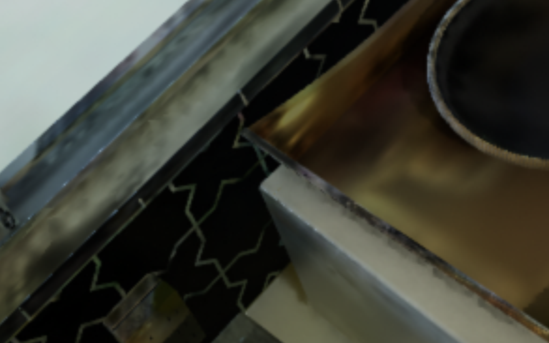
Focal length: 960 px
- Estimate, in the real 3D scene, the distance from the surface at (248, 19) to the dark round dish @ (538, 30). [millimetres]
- 315 millimetres
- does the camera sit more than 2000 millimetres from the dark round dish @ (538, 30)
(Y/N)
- N
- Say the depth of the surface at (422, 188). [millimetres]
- 918 millimetres
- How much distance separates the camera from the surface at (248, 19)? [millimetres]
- 1066 millimetres
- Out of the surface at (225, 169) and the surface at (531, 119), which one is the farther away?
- the surface at (225, 169)
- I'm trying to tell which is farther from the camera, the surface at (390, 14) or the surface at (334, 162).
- the surface at (390, 14)
